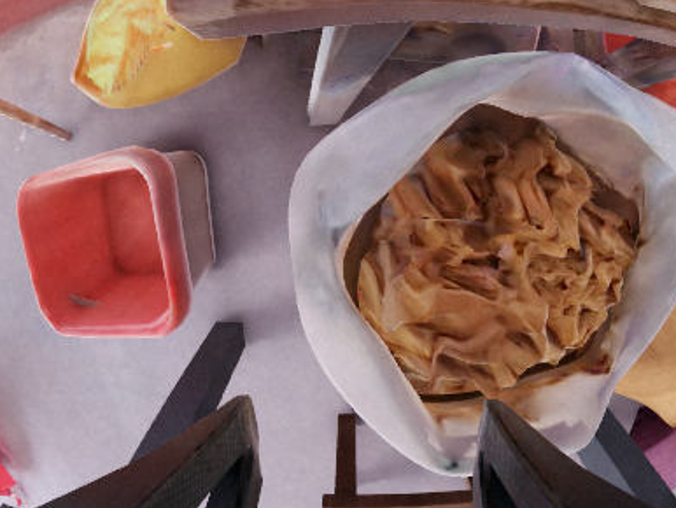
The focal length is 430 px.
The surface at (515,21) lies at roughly 14.9 centimeters from the camera.
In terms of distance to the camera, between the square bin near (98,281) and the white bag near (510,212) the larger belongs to the square bin.
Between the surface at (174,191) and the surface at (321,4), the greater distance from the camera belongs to the surface at (174,191).
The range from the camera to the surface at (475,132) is 33.4 centimeters.
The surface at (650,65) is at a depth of 21.1 centimeters.
